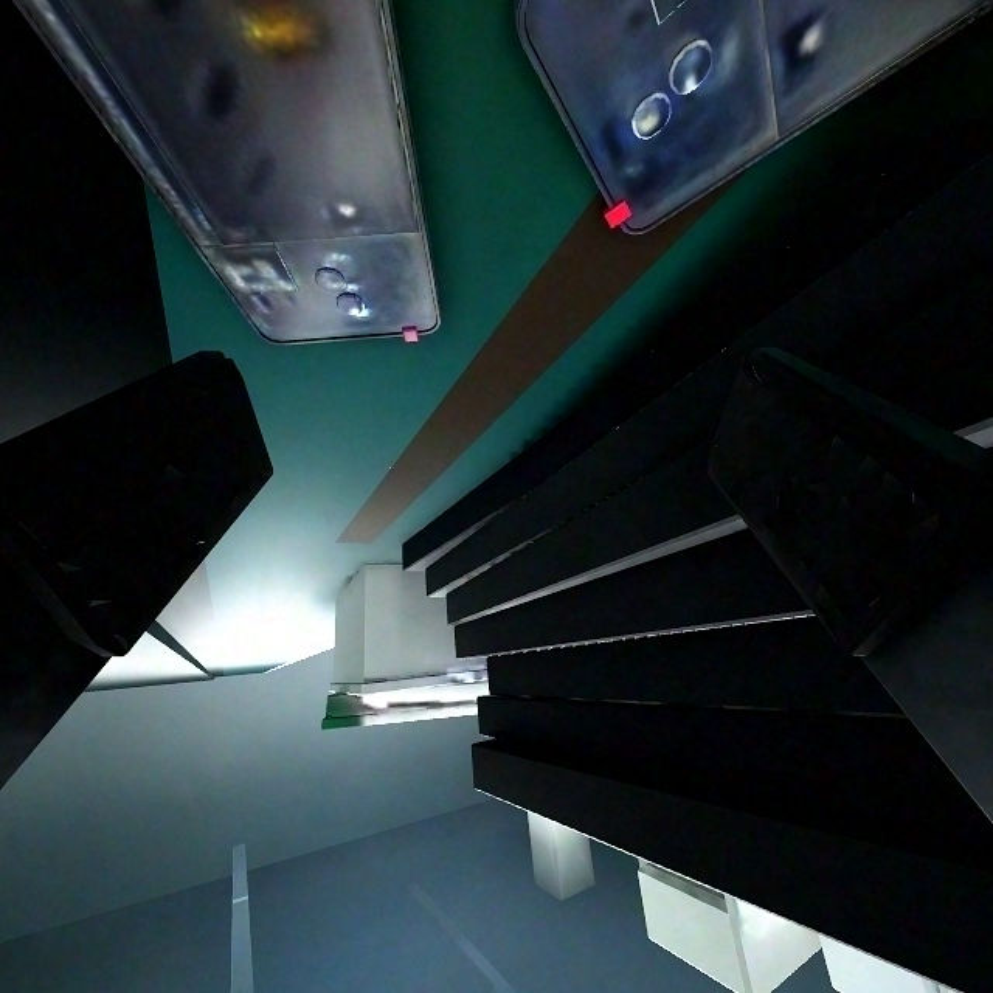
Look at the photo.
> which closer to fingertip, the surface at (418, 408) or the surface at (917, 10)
The surface at (917, 10).
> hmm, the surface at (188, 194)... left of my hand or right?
Left.
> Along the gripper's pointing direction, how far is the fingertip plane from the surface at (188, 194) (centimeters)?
7.5 cm.
